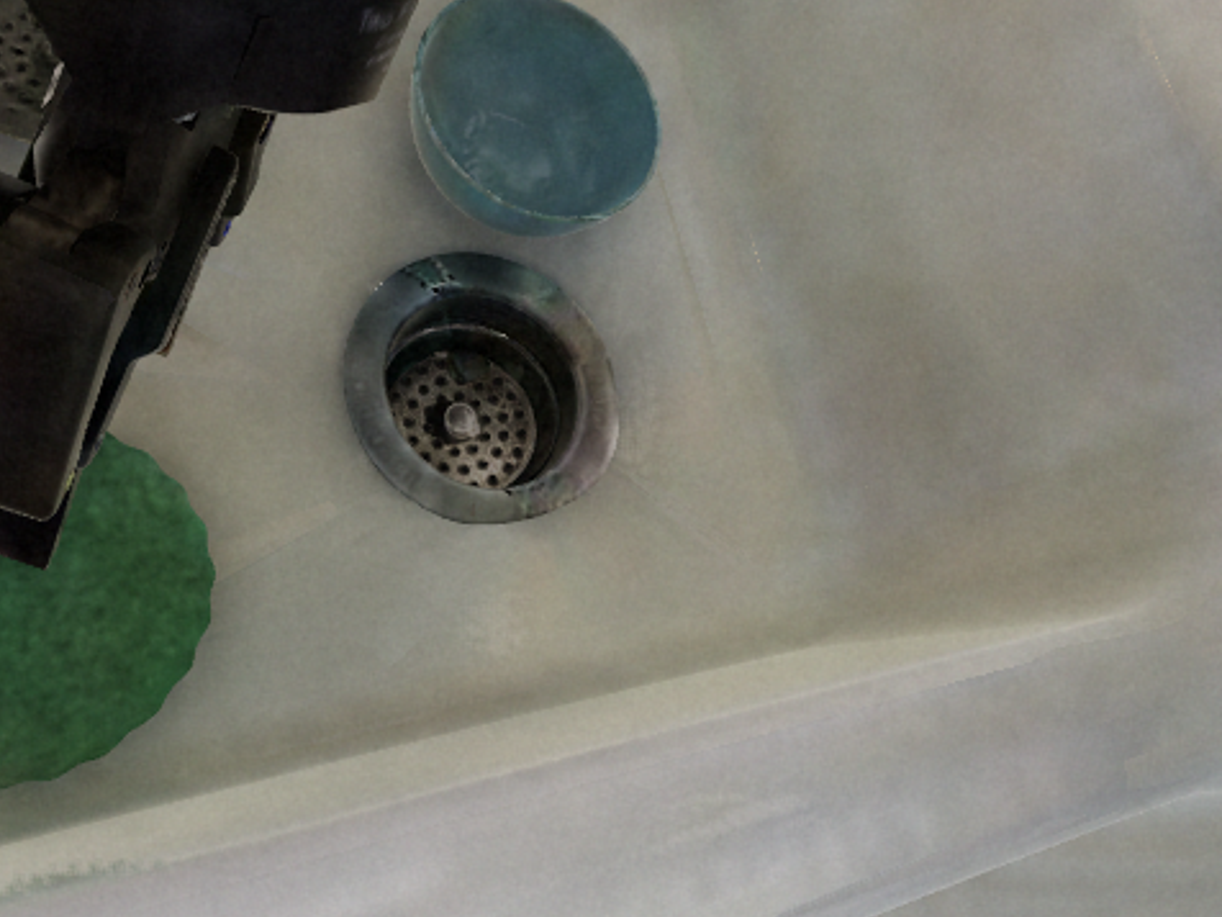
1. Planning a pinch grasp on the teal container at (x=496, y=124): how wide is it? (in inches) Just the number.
4.0
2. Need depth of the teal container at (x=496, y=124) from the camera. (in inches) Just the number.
17.0
